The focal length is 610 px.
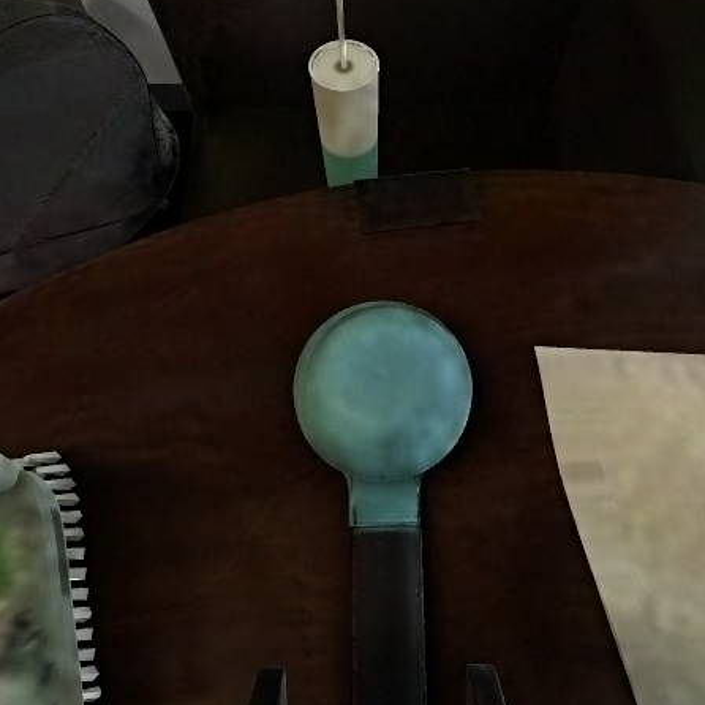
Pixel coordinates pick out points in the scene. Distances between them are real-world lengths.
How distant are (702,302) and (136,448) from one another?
0.720 ft

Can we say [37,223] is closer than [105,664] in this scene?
No

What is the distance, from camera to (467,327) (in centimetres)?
23.1

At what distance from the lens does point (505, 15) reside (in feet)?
3.383

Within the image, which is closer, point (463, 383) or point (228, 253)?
point (463, 383)

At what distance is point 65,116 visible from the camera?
1.114 meters

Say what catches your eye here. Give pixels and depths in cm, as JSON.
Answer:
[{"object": "light blue utensil", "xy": [391, 358], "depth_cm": 18.6}, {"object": "tumbler", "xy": [346, 160], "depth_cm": 87.6}]

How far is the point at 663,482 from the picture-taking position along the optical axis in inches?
8.04

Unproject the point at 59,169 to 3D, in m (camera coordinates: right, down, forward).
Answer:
(-0.506, -0.318, 1.067)

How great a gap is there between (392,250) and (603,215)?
90 mm

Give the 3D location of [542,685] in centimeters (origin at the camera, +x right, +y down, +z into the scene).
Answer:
(5.8, 10.0, 18.5)

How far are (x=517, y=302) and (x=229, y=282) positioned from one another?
4.49 inches

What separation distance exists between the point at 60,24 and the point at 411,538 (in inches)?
53.44

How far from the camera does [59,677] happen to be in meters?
0.165

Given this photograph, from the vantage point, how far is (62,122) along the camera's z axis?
1109 millimetres

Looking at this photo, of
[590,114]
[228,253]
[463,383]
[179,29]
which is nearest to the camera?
[463,383]

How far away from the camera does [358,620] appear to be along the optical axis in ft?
0.615

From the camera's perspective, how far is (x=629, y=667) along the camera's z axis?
18.3cm
